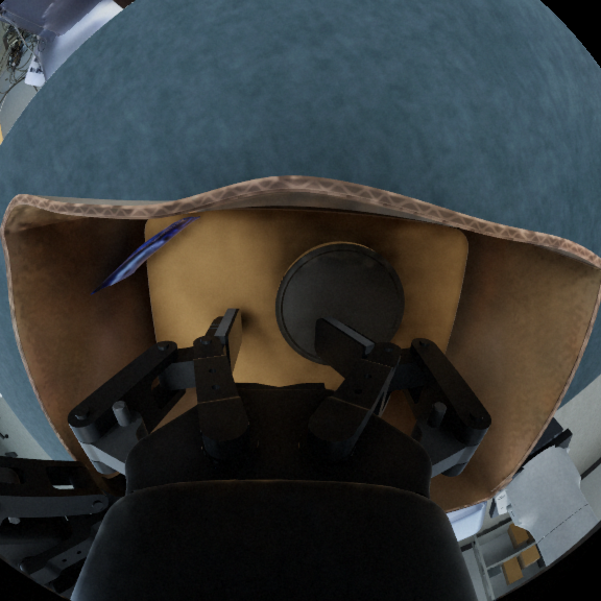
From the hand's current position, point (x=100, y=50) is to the left.
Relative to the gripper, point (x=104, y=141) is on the left.
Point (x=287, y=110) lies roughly 16.3 cm from the fingertips.
